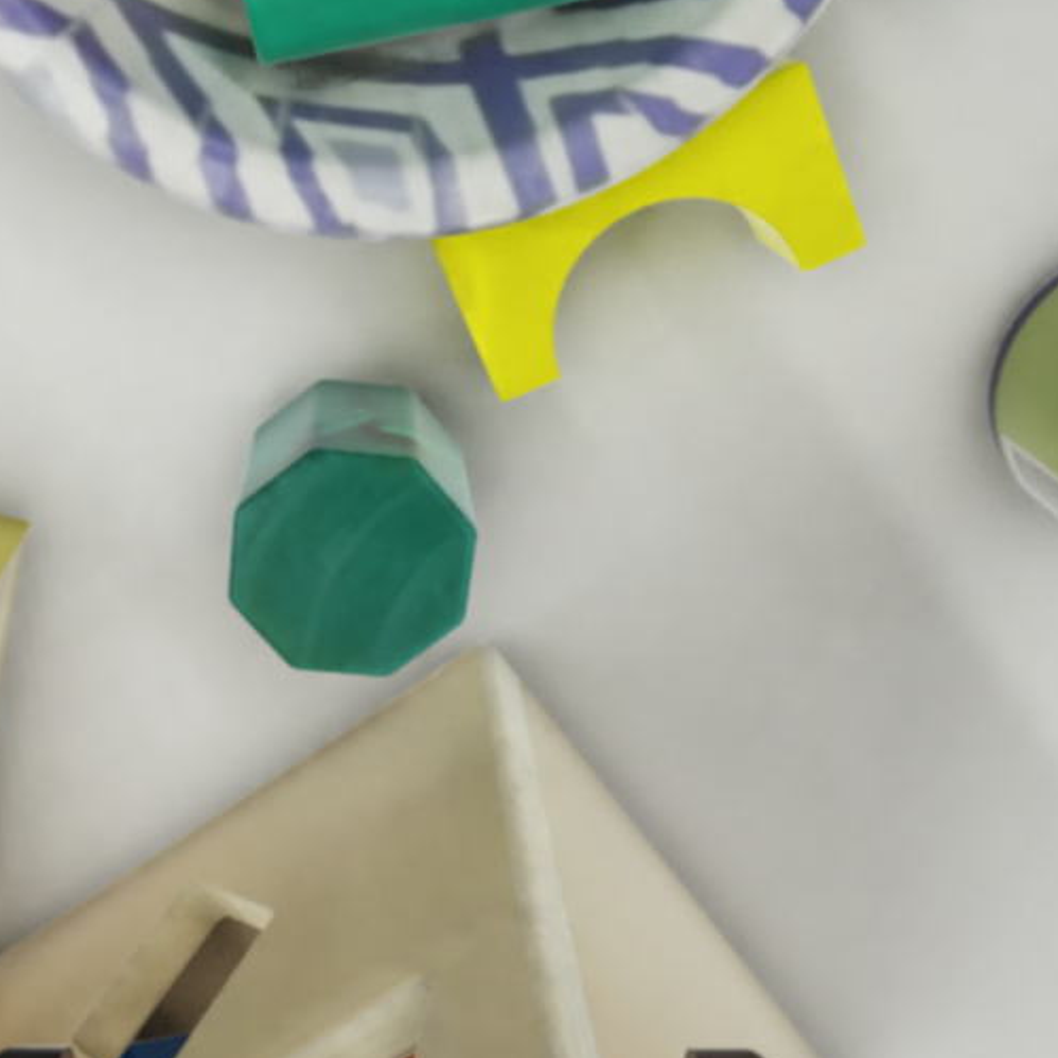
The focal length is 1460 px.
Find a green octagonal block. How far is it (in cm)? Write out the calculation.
Pixel: (357, 495)
Endpoints: (233, 517), (477, 539)
Apparent span = √((477 - 233)² + (539 - 517)²) = 245 px
Physical span ≈ 3.8 cm
Distance from the camera = focal length · physical span / apparent span = 1460 · 3.8 / 245 = 22.6 cm
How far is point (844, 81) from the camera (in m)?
0.24
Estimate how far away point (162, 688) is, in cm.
28.4
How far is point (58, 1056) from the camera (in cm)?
12.4
